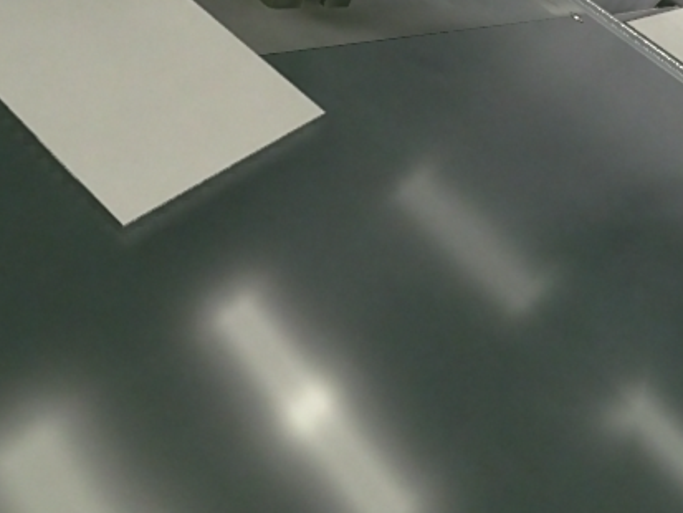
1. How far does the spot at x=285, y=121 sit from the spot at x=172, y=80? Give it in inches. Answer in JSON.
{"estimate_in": 0.7}
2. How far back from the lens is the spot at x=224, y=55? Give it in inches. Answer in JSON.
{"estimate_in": 2.8}
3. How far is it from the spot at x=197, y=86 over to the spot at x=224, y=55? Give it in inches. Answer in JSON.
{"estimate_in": 0.5}
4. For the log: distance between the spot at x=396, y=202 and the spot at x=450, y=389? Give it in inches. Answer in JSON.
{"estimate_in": 1.2}
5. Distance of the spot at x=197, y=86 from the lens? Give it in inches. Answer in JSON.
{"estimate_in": 2.5}
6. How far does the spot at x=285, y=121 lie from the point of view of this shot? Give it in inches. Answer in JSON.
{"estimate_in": 2.7}
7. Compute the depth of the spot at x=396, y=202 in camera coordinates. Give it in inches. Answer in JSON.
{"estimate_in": 2.8}
